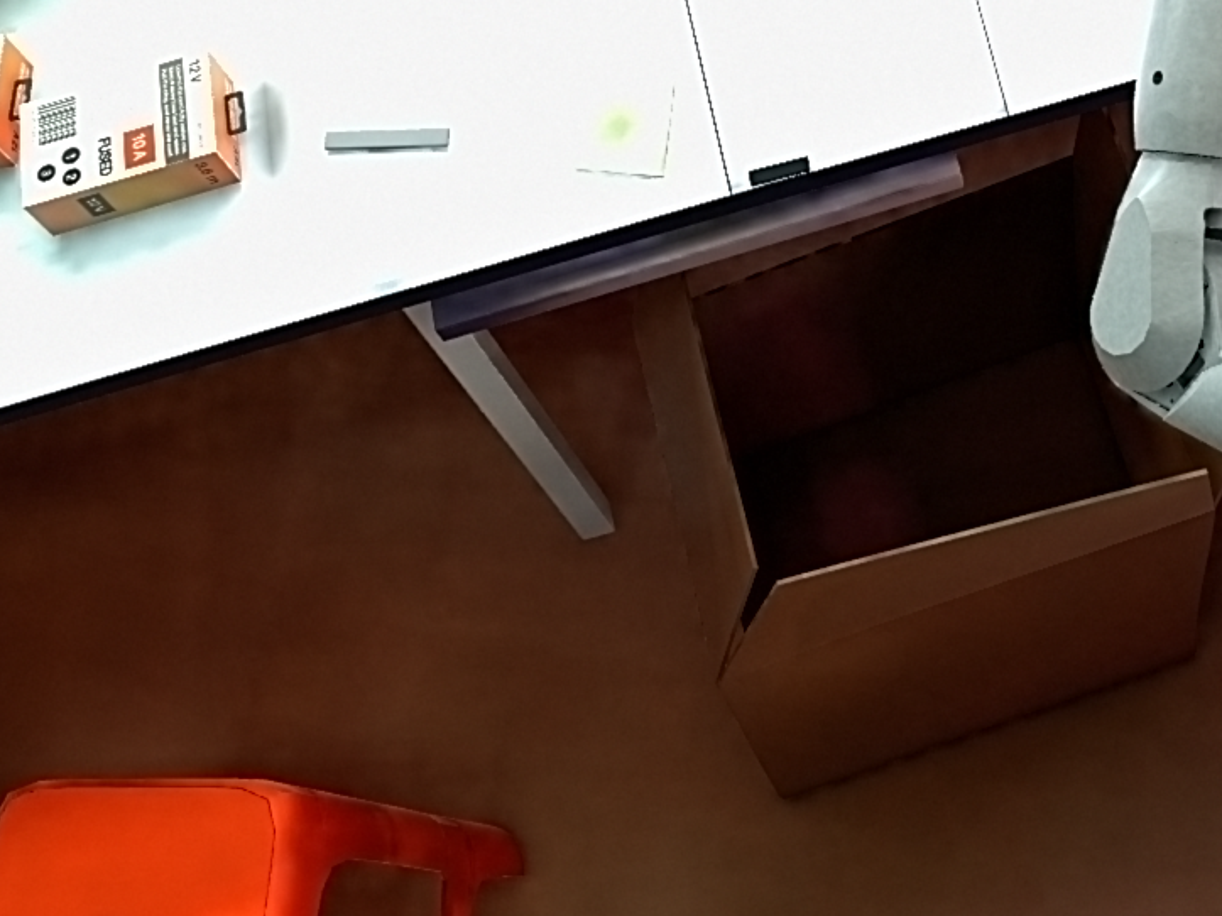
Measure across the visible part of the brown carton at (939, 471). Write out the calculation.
True size ≈ 52.8 cm
Edges: (853, 236), (1028, 713)
Size in pixels = sqrt((1028 - 853)^2 + (713 - 236)^2) = 508 px
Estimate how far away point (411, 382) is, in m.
2.33
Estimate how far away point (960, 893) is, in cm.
192.8
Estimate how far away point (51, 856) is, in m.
1.65
